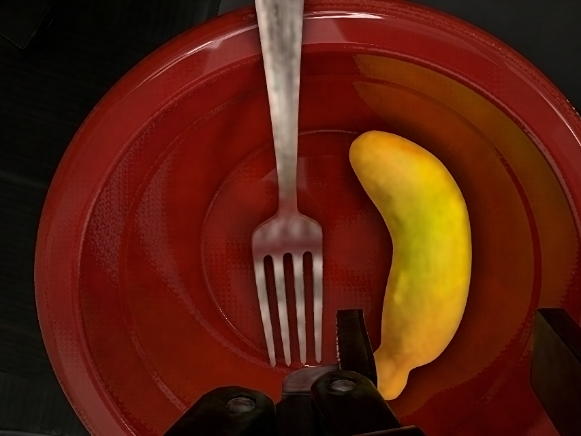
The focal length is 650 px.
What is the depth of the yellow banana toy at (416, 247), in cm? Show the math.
Physical size: about 7.8 cm
Edges: (403, 137), (430, 361)
Size in pixels = sqrt((430 - 403)^2 + (361 - 137)^2) = 226 px
Distance from the camera = focal length * physical size / size in pixels = 650 * 7.8 / 226 = 22.4 cm
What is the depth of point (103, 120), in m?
0.176
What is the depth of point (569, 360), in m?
0.137
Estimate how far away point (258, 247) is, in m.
0.228
